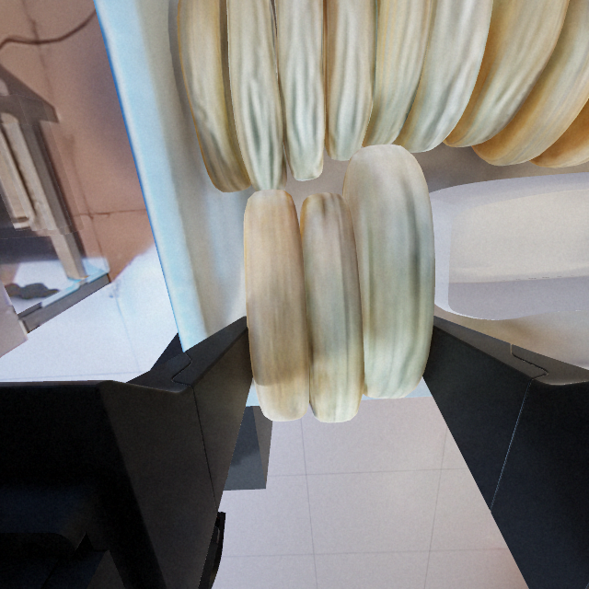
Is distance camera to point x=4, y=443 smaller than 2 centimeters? No.
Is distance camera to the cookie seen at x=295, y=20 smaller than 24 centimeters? Yes.
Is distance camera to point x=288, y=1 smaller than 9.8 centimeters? No.
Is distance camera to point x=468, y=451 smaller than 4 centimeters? No.
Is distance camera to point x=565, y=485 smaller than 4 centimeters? No.
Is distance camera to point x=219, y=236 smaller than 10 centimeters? No.
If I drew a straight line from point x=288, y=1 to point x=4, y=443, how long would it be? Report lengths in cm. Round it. About 17 centimeters, straight-line.
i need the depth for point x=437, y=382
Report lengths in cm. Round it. Point x=437, y=382 sits about 9 centimeters away.
